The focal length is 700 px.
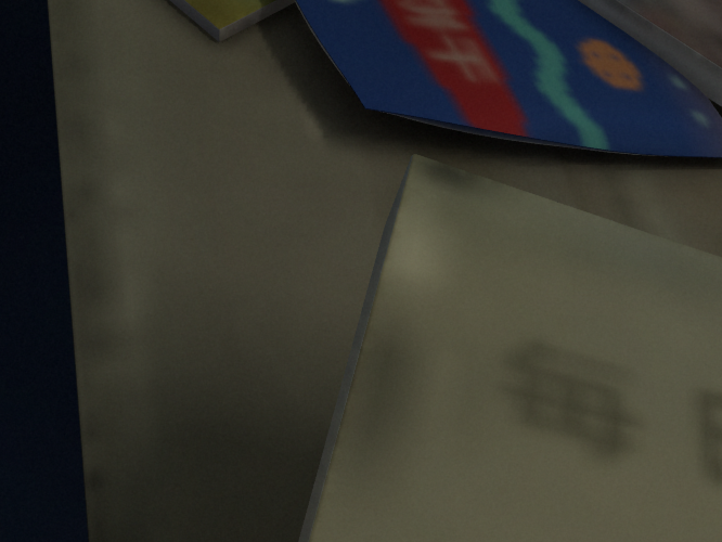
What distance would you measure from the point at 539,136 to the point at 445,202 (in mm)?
188

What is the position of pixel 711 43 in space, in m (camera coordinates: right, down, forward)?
(0.179, -0.116, 0.344)

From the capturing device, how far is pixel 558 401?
11.5cm

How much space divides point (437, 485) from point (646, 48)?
1.030 feet

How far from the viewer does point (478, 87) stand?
302mm

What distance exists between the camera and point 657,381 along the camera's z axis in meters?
0.121

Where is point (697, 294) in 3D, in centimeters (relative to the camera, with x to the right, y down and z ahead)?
(6.7, 0.4, 13.1)

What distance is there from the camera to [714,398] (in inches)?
4.78

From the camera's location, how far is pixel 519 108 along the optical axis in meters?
0.303

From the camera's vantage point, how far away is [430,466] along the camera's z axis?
10.6cm

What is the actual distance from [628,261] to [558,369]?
0.029 m

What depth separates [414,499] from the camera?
0.339 feet

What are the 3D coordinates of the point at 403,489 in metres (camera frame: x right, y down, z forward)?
(0.007, 0.033, 0.104)

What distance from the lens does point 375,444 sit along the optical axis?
10.6 cm

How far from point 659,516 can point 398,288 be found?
0.191 ft

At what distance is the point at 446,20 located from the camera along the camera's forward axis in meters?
0.317
